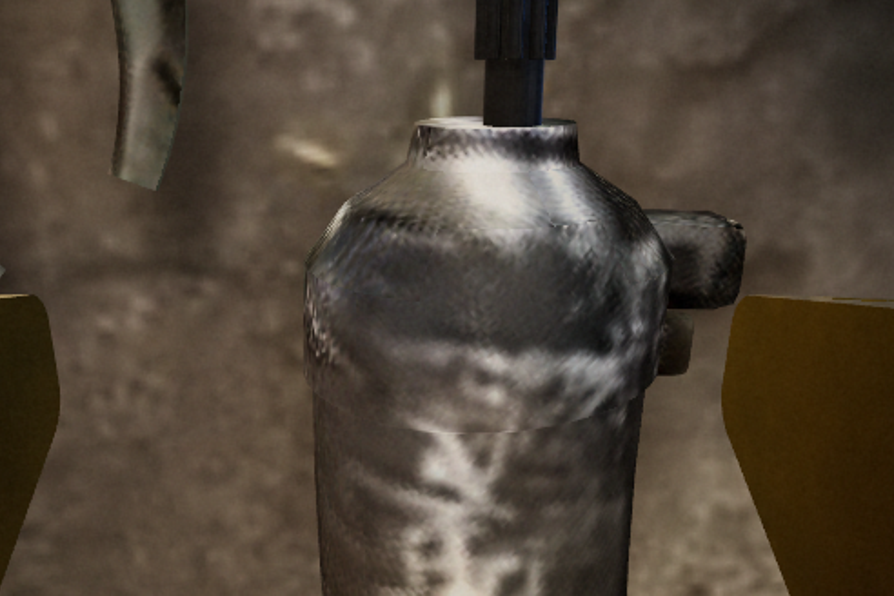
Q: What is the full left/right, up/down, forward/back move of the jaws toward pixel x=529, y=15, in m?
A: right: 0.019 / up: 0.030 / forward: 0.036
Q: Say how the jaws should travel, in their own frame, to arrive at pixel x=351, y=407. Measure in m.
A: left: 0.005 / down: 0.020 / forward: 0.018
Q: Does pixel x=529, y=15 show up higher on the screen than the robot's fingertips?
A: yes
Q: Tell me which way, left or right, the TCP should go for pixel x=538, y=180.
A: right
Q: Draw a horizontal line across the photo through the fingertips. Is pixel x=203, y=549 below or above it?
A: below
